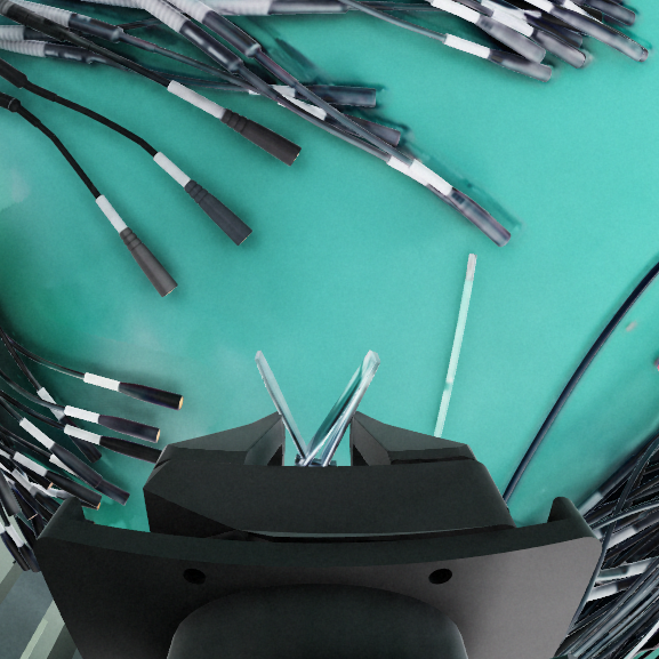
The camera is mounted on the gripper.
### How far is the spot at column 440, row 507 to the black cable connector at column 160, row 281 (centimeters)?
16.9 cm

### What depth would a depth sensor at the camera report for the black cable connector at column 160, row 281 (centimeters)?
21.4 cm

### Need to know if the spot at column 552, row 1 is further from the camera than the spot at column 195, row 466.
yes

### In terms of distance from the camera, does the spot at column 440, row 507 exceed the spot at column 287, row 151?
no

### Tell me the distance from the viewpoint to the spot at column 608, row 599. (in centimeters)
26.4 cm

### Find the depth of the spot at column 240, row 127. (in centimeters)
18.9 cm

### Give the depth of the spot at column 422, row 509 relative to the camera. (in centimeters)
8.7 cm

